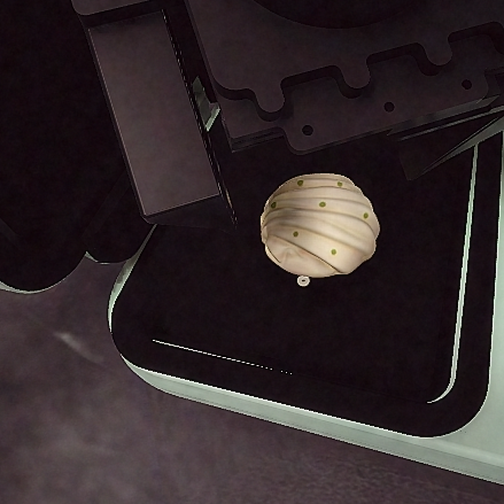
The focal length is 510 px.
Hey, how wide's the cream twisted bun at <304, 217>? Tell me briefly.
Roughly 2.1 inches.
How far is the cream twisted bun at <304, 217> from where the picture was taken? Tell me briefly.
About 9.2 inches.
